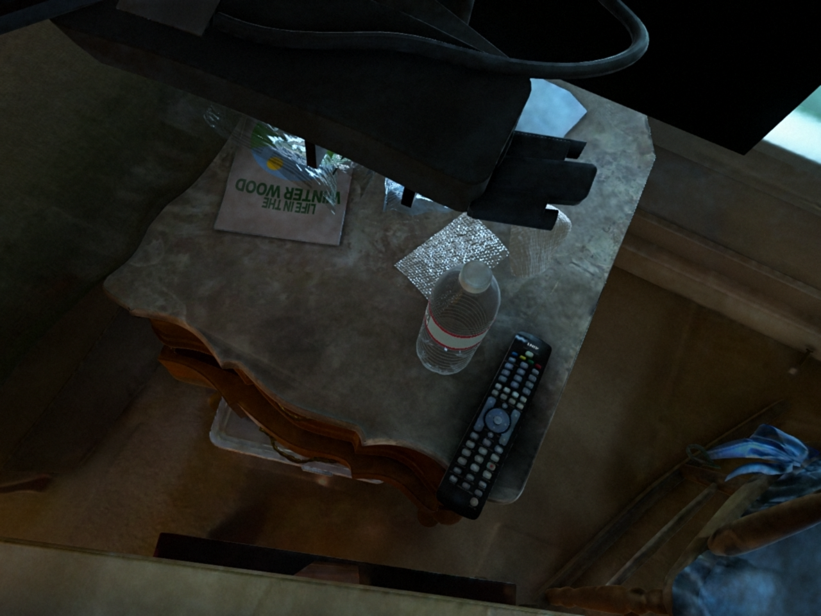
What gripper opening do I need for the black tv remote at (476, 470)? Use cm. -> roughly 4.8 centimeters
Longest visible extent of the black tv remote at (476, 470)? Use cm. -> roughly 21.1 centimeters
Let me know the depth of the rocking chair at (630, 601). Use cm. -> roughly 79.3 centimeters
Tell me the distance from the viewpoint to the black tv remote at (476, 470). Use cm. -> roughly 56.1 centimeters
